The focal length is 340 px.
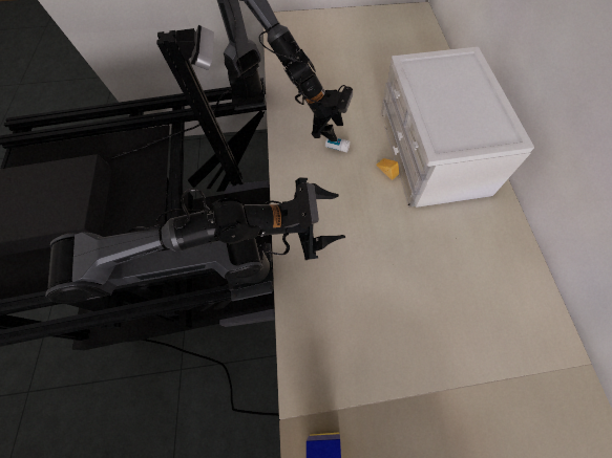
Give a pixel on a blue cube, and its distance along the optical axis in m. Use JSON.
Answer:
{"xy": [324, 452], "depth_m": 0.647}

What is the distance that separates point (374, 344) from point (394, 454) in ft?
0.66

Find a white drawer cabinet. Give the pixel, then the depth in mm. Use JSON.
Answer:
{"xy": [464, 129], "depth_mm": 731}

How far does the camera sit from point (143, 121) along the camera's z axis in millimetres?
1082

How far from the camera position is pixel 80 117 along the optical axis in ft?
3.71

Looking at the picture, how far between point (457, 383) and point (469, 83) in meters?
0.71

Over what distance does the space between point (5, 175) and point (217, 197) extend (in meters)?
0.75

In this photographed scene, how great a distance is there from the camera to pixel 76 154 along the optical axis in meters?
1.08

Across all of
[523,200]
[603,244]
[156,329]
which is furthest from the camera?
[156,329]

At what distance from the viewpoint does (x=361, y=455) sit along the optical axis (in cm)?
74.4

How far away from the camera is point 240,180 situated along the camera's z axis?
0.98 m

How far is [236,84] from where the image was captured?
100.8 centimetres

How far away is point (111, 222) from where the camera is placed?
985 millimetres

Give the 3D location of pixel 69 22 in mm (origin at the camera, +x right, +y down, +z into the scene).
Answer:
(-922, -834, 1308)

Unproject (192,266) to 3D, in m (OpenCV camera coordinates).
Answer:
(-0.209, 0.059, 0.685)

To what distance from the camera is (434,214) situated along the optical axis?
90.9 cm

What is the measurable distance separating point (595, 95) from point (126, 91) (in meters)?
1.85

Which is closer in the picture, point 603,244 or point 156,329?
point 603,244

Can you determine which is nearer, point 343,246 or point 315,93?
point 315,93
